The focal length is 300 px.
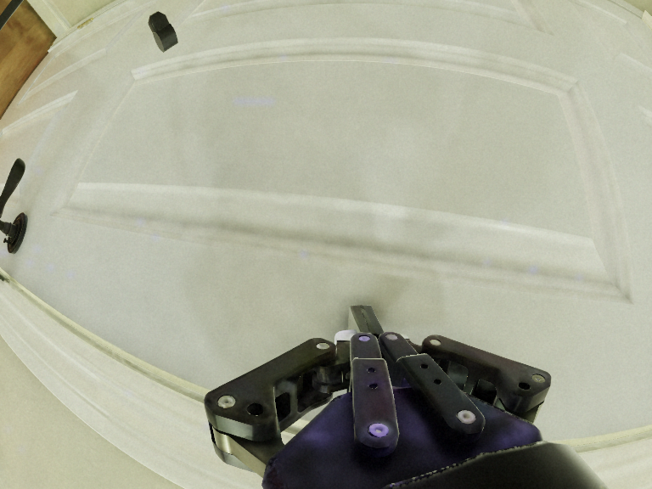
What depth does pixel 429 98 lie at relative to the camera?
227 millimetres

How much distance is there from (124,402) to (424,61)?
1.340ft

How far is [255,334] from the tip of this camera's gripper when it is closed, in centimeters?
6.7

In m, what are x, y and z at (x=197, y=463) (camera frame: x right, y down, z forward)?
(-0.082, 0.140, 0.141)

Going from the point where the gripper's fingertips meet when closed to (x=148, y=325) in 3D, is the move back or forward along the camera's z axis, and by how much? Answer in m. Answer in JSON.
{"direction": "forward", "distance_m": 0.028}

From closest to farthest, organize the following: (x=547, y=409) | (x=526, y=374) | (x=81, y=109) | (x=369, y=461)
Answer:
1. (x=369, y=461)
2. (x=526, y=374)
3. (x=547, y=409)
4. (x=81, y=109)

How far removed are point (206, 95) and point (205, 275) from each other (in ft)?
0.65

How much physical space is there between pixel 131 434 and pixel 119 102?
422 mm

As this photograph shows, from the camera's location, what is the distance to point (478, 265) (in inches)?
7.29

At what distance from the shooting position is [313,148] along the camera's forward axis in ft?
0.74

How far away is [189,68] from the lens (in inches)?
12.53

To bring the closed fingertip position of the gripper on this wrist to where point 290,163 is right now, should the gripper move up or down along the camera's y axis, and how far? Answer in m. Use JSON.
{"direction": "up", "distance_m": 0.107}

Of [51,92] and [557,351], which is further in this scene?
[51,92]

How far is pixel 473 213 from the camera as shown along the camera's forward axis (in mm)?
187

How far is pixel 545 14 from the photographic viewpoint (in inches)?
10.42

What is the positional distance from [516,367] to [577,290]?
128 mm

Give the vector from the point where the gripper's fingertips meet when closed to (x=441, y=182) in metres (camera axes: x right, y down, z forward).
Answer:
(0.063, -0.088, 0.030)

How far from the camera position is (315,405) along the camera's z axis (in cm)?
11.0

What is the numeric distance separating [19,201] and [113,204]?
294 millimetres

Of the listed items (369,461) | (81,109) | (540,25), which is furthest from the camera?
(81,109)

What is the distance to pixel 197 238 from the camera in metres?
0.22

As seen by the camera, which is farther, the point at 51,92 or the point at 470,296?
the point at 51,92

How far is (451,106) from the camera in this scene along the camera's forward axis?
22.1 centimetres

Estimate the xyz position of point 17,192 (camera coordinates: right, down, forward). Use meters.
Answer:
(-0.564, -0.095, 0.328)

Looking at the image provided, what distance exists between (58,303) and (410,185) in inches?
14.07

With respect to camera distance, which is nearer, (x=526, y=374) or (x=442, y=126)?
(x=526, y=374)

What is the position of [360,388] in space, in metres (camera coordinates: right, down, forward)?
(0.010, 0.043, 0.082)
